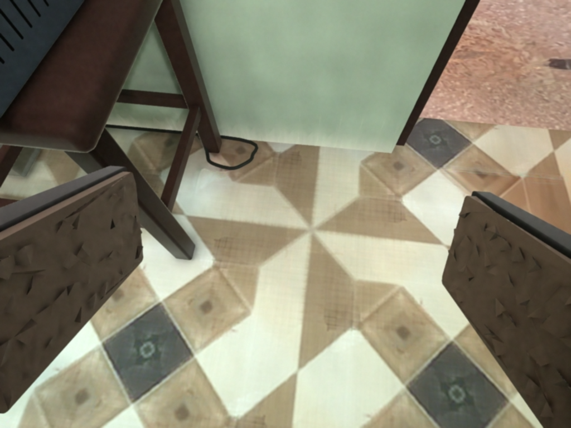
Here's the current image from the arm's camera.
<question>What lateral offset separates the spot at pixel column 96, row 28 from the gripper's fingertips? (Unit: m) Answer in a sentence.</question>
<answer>With respect to the gripper tips, the lateral displacement of the spot at pixel column 96, row 28 is 0.236 m to the left.</answer>
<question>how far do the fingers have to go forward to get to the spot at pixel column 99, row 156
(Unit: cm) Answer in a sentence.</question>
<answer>In the gripper's forward direction, the gap from the tips to the spot at pixel column 99, row 156 measures 28.0 cm.</answer>
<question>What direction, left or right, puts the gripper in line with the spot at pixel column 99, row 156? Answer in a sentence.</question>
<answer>To line up with the spot at pixel column 99, row 156, the gripper must shift left.</answer>
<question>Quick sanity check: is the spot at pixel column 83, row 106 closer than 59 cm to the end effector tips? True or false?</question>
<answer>True</answer>
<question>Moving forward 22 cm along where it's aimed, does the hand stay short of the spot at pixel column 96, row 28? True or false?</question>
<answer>True</answer>
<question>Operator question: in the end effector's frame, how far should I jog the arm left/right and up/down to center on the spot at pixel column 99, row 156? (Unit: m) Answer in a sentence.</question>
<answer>The sideways and vertical offset from the gripper's axis to the spot at pixel column 99, row 156 is 0.226 m to the left and 0.043 m down.</answer>
